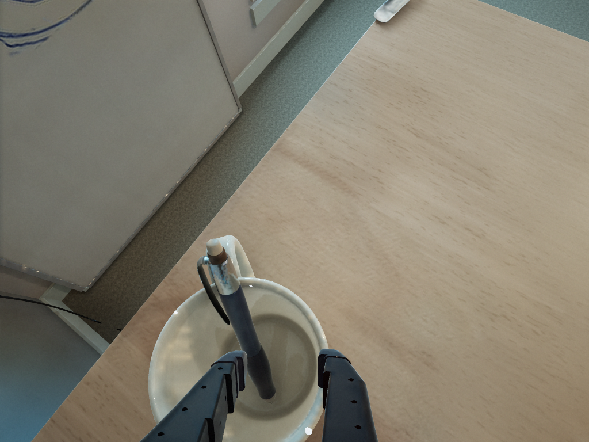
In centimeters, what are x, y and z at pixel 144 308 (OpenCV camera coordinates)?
(-11.2, 6.5, 26.4)

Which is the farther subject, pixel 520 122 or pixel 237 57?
pixel 237 57

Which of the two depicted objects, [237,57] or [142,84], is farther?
[237,57]

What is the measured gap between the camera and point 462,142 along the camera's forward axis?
295mm

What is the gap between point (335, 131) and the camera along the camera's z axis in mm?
308

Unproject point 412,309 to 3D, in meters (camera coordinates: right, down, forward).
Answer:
(0.083, 0.062, 0.251)

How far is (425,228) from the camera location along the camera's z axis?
27.1 centimetres

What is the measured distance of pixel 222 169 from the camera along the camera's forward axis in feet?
4.392

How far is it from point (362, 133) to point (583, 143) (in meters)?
0.177

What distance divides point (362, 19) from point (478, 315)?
1614 millimetres

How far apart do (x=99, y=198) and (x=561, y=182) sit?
1.108 metres

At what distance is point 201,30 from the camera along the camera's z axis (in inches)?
41.55

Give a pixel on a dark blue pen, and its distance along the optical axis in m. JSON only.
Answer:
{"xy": [226, 287], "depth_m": 0.151}

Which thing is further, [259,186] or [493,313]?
[259,186]

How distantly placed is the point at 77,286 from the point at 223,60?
2.900 ft

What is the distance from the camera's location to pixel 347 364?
0.123 metres

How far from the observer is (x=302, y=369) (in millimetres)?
235

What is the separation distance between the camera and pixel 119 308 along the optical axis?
3.877 ft
